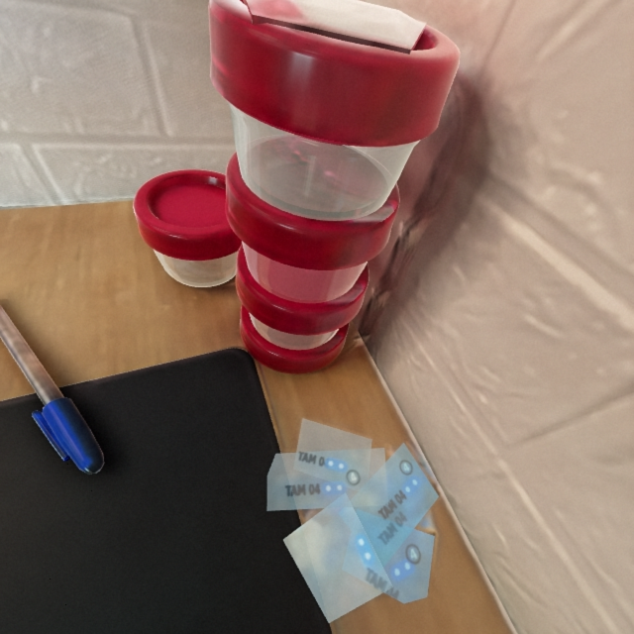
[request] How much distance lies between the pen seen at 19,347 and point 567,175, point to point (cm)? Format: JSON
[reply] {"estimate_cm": 26.0}
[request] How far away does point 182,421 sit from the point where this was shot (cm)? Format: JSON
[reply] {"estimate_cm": 16.7}
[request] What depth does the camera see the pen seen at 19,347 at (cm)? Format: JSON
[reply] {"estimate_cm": 16.7}
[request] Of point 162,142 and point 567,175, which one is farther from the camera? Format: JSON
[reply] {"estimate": "point 162,142"}
